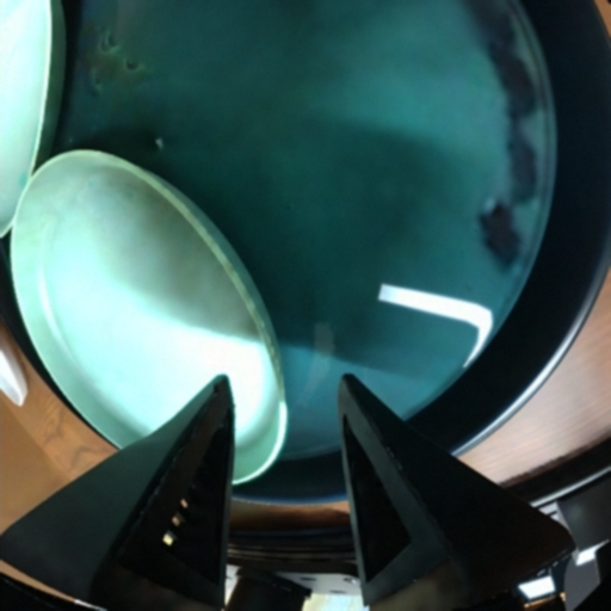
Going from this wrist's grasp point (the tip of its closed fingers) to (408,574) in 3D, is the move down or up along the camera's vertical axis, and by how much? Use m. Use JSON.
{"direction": "down", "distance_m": 0.018}

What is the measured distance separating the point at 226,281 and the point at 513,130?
4.26 inches

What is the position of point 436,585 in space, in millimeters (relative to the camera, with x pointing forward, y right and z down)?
(27, 18, 39)

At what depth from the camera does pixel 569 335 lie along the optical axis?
0.064 meters

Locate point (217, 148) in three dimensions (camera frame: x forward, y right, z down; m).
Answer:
(0.090, -0.029, -0.052)

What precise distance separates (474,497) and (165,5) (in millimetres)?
167

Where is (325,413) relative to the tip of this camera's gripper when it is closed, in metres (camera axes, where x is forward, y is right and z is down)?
(0.032, 0.015, 0.020)

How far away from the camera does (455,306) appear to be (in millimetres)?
93

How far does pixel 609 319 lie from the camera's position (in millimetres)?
79

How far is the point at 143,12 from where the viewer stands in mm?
68

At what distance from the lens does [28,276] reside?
0.134 meters

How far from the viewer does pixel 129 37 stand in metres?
0.074

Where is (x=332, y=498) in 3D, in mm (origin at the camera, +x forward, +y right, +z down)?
(124, 13, 91)

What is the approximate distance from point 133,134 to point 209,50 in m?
0.045

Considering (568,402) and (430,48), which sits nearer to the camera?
(430,48)

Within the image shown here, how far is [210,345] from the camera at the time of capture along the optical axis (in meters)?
0.123

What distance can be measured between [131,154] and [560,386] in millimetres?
203

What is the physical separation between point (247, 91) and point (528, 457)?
205 mm

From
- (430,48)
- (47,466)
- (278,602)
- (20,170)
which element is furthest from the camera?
(47,466)

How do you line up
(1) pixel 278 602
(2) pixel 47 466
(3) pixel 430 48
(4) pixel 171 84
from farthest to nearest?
(2) pixel 47 466, (1) pixel 278 602, (4) pixel 171 84, (3) pixel 430 48

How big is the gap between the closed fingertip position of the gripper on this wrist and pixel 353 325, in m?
0.032

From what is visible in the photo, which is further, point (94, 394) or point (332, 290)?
point (94, 394)

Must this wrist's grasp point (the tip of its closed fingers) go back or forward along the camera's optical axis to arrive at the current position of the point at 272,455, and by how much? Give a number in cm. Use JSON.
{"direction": "forward", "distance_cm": 2.0}

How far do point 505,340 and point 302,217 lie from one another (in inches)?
3.12

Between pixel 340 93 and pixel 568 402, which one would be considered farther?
pixel 568 402

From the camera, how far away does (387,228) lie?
8.8 centimetres

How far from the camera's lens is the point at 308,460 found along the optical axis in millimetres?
145
